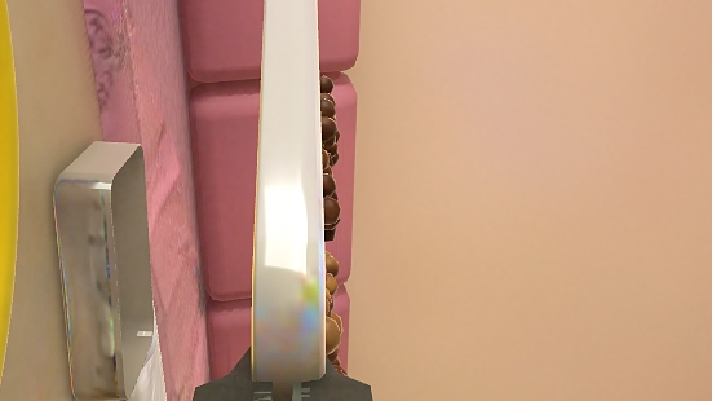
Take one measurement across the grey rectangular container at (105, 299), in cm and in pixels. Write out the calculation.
Real size ~ 22.7 cm
Edges: (96, 141), (112, 400)
Apparent size = sqrt((112 - 96)**2 + (400 - 141)**2) = 259 px
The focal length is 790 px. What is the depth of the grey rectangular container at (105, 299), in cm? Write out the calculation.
Depth = focal length * real size / apparent size = 790 * 22.7 / 259 = 69.2 cm
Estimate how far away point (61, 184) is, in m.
0.627
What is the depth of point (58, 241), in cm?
63.6
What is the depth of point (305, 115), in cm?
15.2
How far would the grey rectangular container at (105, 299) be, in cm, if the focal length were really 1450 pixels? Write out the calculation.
Depth = focal length * real size / apparent size = 1450 * 22.7 / 259 = 127.1 cm
